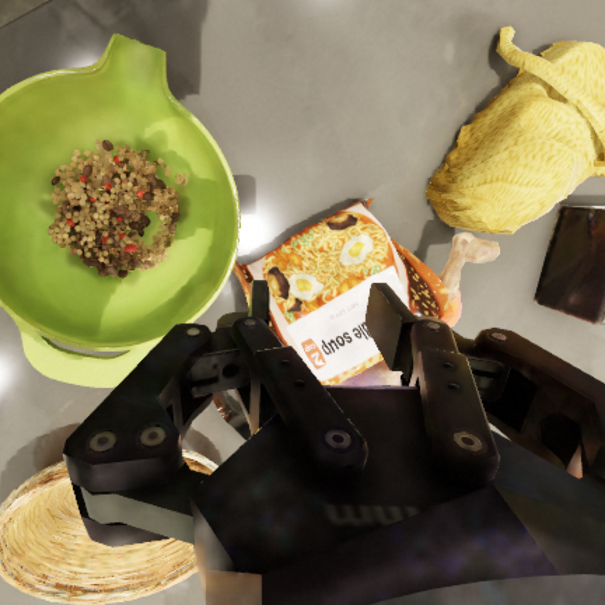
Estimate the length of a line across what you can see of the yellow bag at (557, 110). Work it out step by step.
Real span ~ 17.3 cm
Endpoints: (501, 233), (590, 42)
Span in the image = sqrt((590 - 501)**2 + (233 - 42)**2) = 211 px
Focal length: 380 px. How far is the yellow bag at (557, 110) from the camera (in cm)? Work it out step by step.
Distance = focal length * real span / span in the image = 380 * 17.3 / 211 = 31.2 cm
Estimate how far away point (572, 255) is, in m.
0.40
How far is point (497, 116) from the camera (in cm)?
33.6
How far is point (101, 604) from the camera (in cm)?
39.4
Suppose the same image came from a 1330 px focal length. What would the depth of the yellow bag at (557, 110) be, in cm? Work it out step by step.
Distance = focal length * real span / span in the image = 1330 * 17.3 / 211 = 109.0 cm
